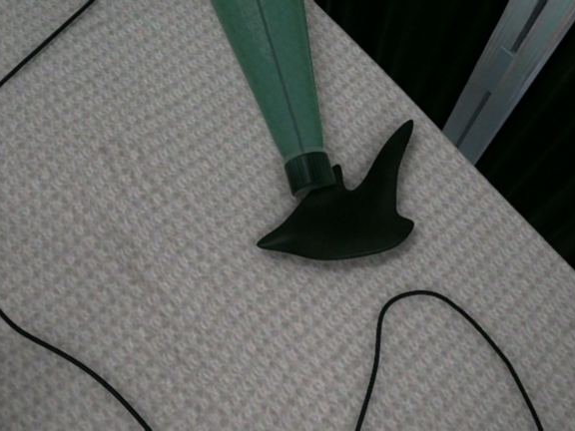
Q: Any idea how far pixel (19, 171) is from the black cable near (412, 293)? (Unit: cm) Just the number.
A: 28.0
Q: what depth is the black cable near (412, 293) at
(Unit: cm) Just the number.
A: 42.6
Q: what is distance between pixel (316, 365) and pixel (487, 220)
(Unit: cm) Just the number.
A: 15.7
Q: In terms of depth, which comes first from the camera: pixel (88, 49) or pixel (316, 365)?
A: pixel (316, 365)
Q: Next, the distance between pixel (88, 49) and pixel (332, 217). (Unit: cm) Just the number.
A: 22.6
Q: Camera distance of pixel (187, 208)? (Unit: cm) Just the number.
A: 44.7
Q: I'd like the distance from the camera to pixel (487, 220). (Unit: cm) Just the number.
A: 45.0
